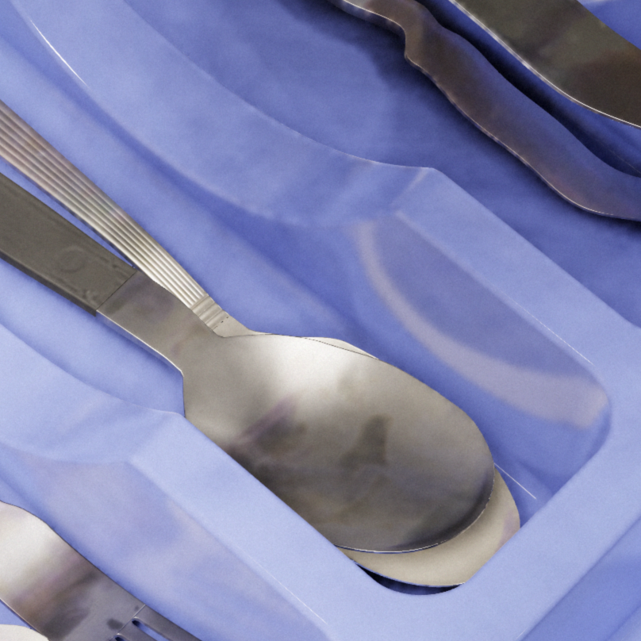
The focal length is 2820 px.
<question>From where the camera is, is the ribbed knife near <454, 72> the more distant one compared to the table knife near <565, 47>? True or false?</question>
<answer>true</answer>
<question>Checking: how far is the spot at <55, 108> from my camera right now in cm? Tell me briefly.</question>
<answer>About 55.5 centimeters.</answer>
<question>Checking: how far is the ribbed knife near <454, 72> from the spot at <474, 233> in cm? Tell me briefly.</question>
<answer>About 7.2 centimeters apart.</answer>
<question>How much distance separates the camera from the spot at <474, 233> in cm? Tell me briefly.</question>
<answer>Maybe 49.5 centimeters.</answer>
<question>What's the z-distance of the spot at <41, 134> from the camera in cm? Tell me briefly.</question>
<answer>About 55.2 centimeters.</answer>
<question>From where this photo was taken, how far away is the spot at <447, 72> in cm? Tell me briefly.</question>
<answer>About 55.9 centimeters from the camera.</answer>
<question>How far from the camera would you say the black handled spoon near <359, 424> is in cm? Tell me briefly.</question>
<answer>Roughly 51.6 centimeters.</answer>
